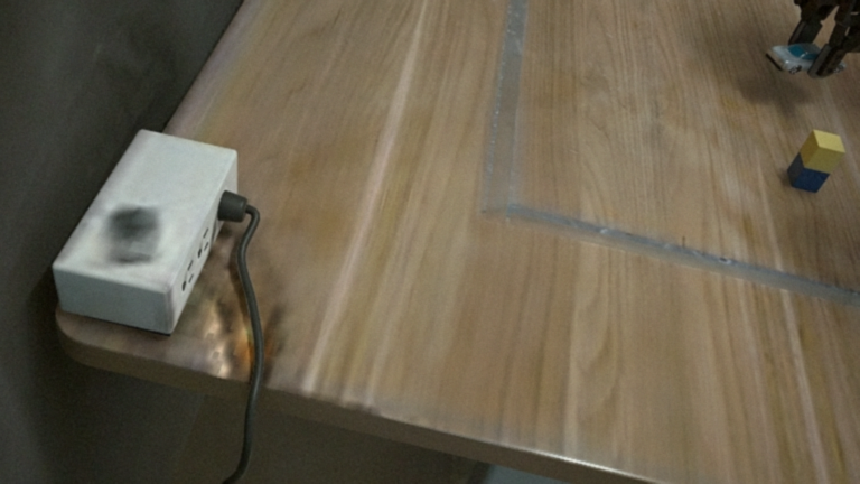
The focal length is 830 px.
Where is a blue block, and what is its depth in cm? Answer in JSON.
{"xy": [806, 183], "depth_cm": 77.4}
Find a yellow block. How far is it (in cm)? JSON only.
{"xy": [821, 146], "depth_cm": 74.3}
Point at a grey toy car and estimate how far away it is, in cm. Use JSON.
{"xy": [797, 63], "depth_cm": 82.7}
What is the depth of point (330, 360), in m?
0.542
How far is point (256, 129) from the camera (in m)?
0.685
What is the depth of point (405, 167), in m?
0.690
